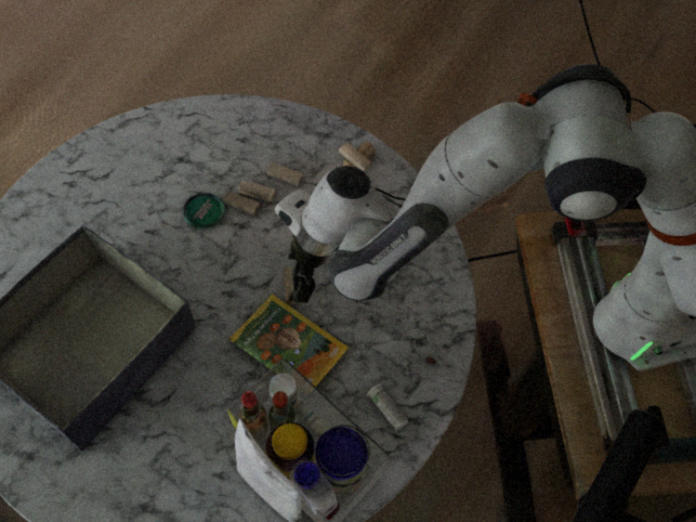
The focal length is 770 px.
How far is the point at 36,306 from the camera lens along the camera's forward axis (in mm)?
1473

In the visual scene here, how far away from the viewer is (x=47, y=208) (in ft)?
5.291

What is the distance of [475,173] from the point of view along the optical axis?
1.022 meters

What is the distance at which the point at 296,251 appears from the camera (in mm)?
1368

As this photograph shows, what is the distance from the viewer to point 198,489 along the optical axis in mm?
1343

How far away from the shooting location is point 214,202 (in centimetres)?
162.8

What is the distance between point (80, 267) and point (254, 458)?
23.97 inches

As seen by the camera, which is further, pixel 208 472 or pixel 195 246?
pixel 195 246

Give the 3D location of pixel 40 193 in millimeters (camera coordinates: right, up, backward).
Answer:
(-655, 143, -1630)

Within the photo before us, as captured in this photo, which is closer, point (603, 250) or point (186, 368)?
point (186, 368)

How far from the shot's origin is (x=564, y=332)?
1.543 m

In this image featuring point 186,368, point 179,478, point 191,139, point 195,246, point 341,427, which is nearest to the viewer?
point 341,427

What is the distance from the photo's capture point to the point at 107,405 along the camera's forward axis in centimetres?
135.1

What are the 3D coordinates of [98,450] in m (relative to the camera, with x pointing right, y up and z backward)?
(-0.448, -0.339, -1.371)

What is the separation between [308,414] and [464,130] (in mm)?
624

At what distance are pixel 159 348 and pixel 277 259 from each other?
0.310 metres

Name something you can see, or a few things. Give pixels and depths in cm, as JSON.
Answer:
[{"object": "dark storage box", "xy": [82, 329], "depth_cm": 147.9}, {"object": "blue-lidded container", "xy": [342, 459], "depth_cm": 124.1}]

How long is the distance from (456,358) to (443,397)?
0.082 meters
